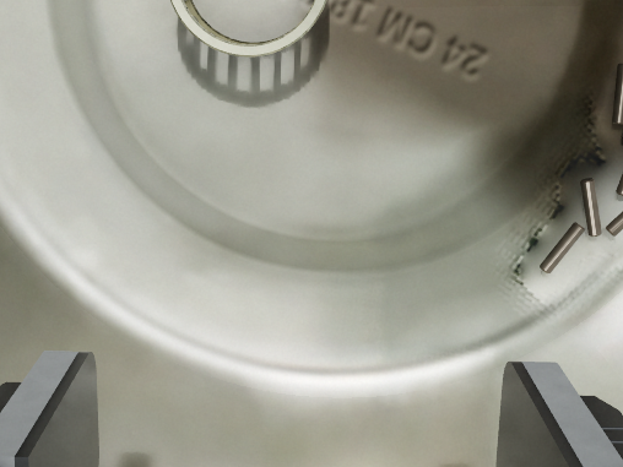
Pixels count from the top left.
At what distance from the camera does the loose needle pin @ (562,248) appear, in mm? 239mm
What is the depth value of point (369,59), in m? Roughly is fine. 0.23m
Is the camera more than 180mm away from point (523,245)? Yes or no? yes
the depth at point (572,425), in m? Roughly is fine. 0.13m
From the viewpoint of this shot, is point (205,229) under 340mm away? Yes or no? yes
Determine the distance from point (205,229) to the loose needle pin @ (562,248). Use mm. 82mm
